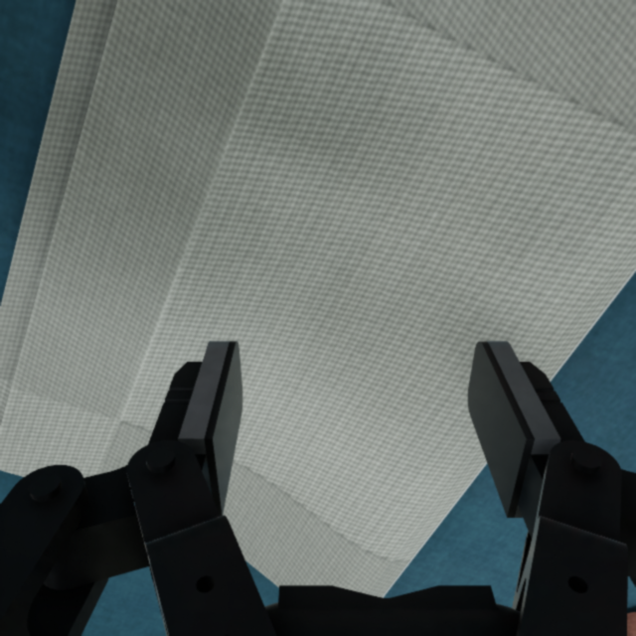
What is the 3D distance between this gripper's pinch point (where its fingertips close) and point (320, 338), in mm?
97

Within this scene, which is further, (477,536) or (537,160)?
(477,536)

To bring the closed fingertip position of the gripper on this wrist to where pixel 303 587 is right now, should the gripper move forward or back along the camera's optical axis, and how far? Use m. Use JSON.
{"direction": "back", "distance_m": 0.061}

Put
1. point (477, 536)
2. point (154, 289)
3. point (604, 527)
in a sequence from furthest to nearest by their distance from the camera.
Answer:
1. point (477, 536)
2. point (154, 289)
3. point (604, 527)

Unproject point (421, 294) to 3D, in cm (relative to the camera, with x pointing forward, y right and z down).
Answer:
(22.2, 4.0, -0.9)

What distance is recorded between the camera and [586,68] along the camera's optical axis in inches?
7.21

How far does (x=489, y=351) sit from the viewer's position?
0.135m

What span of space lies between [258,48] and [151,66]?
3.7cm

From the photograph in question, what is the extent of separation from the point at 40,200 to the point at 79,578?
0.159 meters

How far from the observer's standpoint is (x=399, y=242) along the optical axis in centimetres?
22.0

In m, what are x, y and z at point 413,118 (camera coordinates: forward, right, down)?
(0.204, 0.034, -0.070)

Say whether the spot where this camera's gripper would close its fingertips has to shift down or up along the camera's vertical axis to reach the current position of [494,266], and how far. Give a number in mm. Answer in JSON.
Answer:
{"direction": "up", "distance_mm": 33}

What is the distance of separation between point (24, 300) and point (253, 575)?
0.196 m

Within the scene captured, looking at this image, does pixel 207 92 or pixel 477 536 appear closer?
pixel 207 92

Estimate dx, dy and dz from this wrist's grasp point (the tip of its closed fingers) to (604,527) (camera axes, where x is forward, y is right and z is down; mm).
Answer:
(-54, 35, 19)

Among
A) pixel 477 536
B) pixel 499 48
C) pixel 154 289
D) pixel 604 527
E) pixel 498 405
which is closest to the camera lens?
pixel 604 527

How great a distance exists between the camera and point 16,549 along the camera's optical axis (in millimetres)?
88

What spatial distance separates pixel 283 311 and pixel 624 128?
0.138 metres

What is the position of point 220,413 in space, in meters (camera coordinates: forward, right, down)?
(0.118, -0.020, 0.020)

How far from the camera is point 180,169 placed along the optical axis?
21.1 cm

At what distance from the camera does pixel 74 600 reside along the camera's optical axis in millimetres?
101

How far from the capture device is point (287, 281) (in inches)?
9.21

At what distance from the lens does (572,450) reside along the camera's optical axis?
10.6 centimetres

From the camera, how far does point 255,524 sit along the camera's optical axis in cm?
28.3

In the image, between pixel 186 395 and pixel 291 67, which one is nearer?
pixel 186 395

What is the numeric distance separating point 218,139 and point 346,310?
0.082m
